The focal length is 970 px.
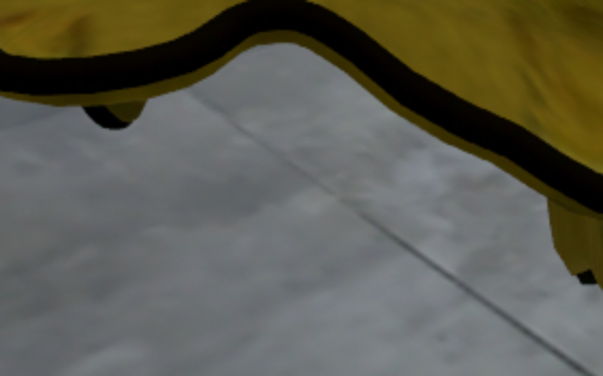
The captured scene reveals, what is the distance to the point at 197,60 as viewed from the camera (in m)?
0.156

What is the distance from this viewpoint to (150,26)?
0.168 meters

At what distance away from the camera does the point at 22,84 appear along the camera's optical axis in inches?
5.98

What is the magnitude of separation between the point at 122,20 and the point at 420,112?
54 mm

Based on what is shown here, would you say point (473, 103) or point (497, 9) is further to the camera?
point (497, 9)

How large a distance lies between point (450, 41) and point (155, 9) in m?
0.052

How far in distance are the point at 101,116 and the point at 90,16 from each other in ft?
0.322

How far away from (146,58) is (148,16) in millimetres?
21

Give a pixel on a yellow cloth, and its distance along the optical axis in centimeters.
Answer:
(501, 80), 16.8 centimeters

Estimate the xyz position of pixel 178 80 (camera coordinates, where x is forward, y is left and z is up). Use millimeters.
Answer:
(159, 20, 17)

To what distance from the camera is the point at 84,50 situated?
6.39 inches

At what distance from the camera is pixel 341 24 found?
6.47 inches

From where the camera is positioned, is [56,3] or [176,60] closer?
[176,60]

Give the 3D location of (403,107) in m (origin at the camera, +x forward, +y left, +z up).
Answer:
(0.161, -0.017, 0.013)

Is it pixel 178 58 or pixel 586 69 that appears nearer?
pixel 178 58

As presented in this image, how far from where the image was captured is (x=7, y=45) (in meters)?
0.168

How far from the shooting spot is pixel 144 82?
0.153 meters

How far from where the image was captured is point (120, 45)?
0.534 feet
